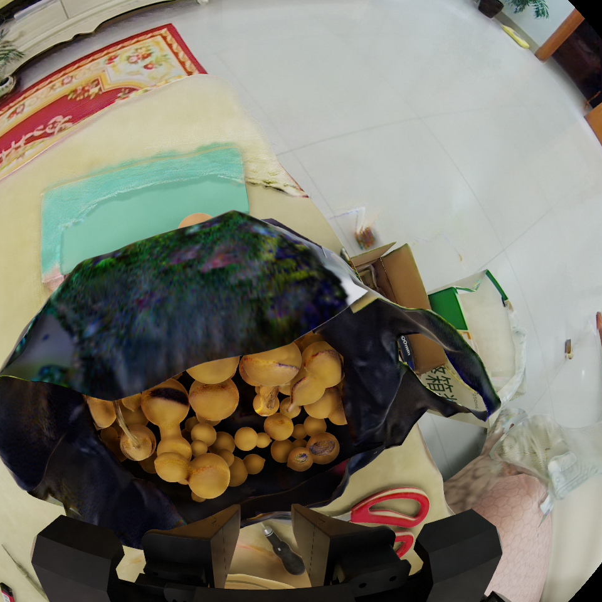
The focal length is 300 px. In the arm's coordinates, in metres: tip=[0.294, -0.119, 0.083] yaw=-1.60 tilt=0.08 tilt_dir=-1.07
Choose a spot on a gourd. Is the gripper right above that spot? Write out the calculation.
Gourd: at (209, 480)
Going straight down, the gripper lands at: (257, 465)
Offset right in the image ≈ -0.037 m
Offset up in the image ≈ 0.007 m, after correcting for the viewing angle (in raw pixels, the point is below the landing spot)
Image right, in the arm's axes = (cos(yaw), sin(yaw)) = (cos(-1.60), sin(-1.60)) = (-0.029, -1.000)
Image up, in the arm's axes = (-sin(yaw), cos(yaw)) = (1.000, -0.029)
Move = offset right × image right + offset up × image up = -0.037 × (-0.029, -1.000) + 0.007 × (1.000, -0.029) = (0.008, 0.037) m
Goal = tip + move = (0.294, -0.119) + (0.008, 0.037) = (0.302, -0.082) m
Distance to move = √(0.008² + 0.037²) = 0.038 m
Lined up (within 0.02 m)? 0.038 ≥ 0.02, so no
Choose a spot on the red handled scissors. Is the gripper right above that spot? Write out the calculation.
Red handled scissors: at (407, 492)
Going straight down, the gripper lands at: (257, 465)
Offset right in the image ≈ 0.158 m
Offset up in the image ≈ -0.058 m
Image right, in the arm's axes = (cos(yaw), sin(yaw)) = (cos(-1.60), sin(-1.60)) = (-0.029, -1.000)
Image up, in the arm's axes = (-sin(yaw), cos(yaw)) = (1.000, -0.029)
Move = offset right × image right + offset up × image up = 0.158 × (-0.029, -1.000) + (-0.058) × (1.000, -0.029) = (-0.063, -0.156) m
Goal = tip + move = (0.294, -0.119) + (-0.063, -0.156) = (0.231, -0.275) m
Distance to move = √((-0.063)² + (-0.156)²) = 0.168 m
Lined up (within 0.02 m)? 0.168 ≥ 0.02, so no
